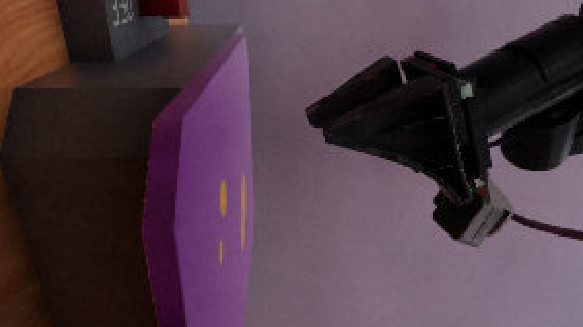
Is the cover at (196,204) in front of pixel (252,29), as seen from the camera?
Yes.
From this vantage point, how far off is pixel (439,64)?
29.3cm.
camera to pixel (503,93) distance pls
30.0cm.
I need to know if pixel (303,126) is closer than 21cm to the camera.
No.
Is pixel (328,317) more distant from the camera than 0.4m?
Yes.
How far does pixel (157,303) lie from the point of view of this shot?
8.1cm.
